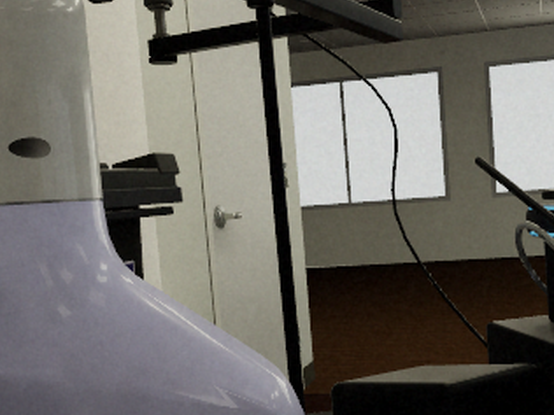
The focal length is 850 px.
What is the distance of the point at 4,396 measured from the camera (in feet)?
0.940

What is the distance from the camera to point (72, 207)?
1.061 ft

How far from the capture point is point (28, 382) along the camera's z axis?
0.289m

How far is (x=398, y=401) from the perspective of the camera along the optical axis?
537 mm

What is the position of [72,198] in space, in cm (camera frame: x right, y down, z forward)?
(-7.5, -0.3, 32.4)

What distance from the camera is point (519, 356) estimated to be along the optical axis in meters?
0.601

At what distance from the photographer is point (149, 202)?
155.6 cm

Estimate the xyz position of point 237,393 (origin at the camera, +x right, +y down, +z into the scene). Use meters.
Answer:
(-0.014, 0.068, 0.313)

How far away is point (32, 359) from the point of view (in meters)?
0.294

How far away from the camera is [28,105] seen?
311 mm

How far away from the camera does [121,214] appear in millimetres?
1499

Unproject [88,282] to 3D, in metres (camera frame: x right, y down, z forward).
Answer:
(-0.068, 0.028, 0.316)
